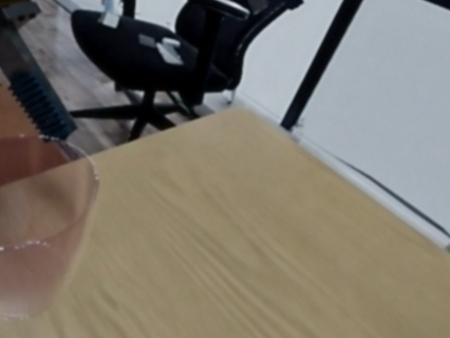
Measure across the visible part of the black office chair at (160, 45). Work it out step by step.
Real size ≈ 62.1 cm
Edges: (70, 25), (243, 64)
Size in pixels = sqrt((243 - 70)^2 + (64 - 25)^2) = 177 px
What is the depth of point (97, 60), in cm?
102.2
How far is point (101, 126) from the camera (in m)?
1.507
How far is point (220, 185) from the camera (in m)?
0.342
